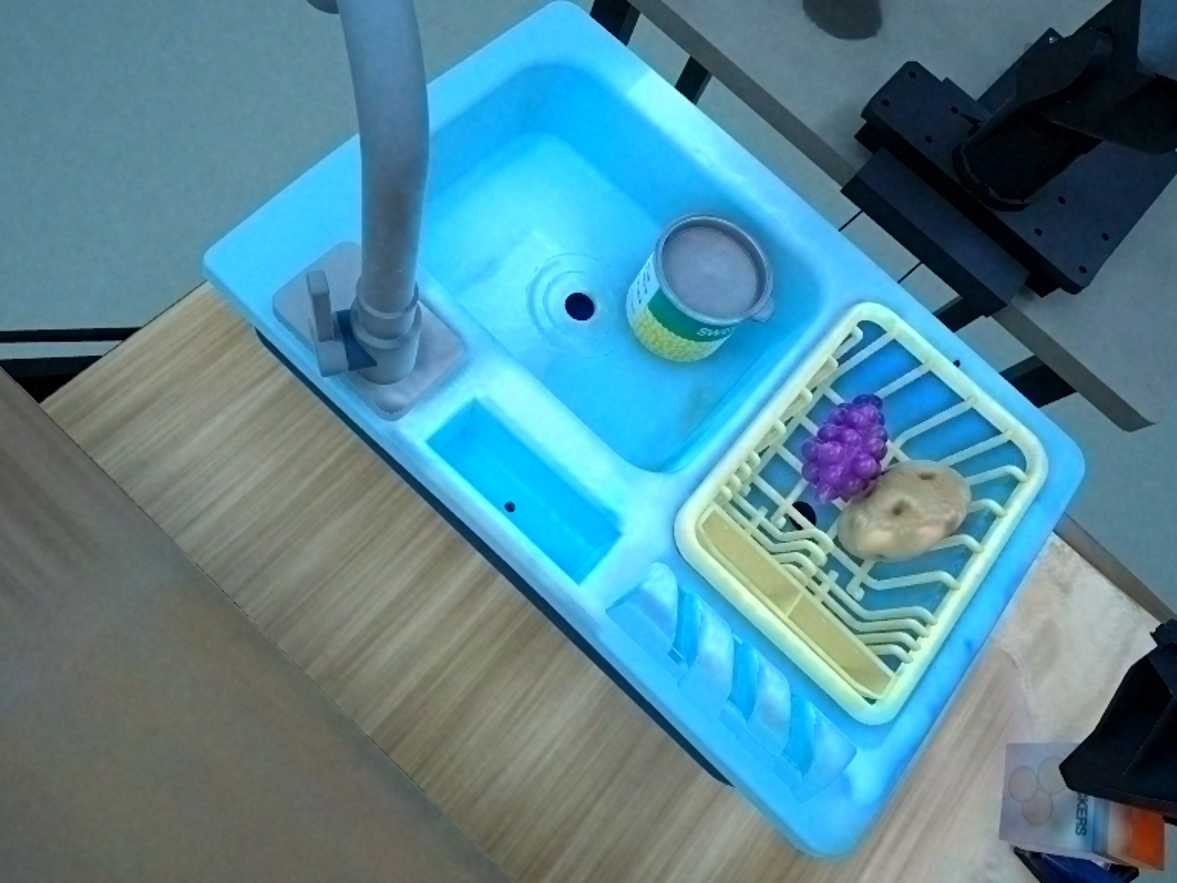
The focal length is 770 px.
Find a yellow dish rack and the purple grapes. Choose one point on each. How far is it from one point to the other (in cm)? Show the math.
Yellow dish rack: pixel (808, 644), depth ≈ 33.9 cm
Purple grapes: pixel (854, 433), depth ≈ 39.2 cm
Gap in the image plane ≈ 10.3 cm
Depth gap = 39.2 − 33.9 = 5.3 cm
Distance = √(gap in the image plane² + depth gap²) = √(10.3² + 5.3²) = 11.6 cm
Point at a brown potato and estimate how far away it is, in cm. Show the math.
Location: (931, 489)
Edges: (847, 551), (957, 473)
Span in pixels = √((957 − 847)² + (551 − 473)²) = 135 px
Physical span ≈ 6.8 cm
Distance = focal length × physical span ÷ span in pixels = 770 × 6.8 ÷ 135 = 38.8 cm
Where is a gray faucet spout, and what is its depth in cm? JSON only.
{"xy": [385, 281], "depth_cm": 26.1}
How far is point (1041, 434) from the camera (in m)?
0.407
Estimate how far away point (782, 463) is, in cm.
43.3
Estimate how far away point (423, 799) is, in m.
0.286
